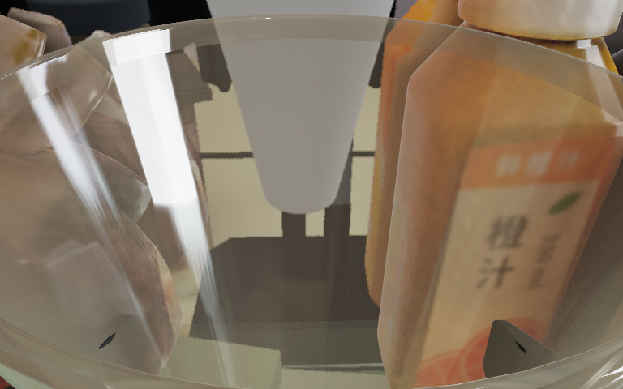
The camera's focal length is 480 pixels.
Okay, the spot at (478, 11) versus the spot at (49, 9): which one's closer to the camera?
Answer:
spot at (478, 11)
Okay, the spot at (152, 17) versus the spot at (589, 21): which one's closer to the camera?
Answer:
spot at (589, 21)
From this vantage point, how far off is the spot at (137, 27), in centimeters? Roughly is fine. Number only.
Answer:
15
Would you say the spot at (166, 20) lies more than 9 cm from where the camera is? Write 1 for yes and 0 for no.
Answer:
1
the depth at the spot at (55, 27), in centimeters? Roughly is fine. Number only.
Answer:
15
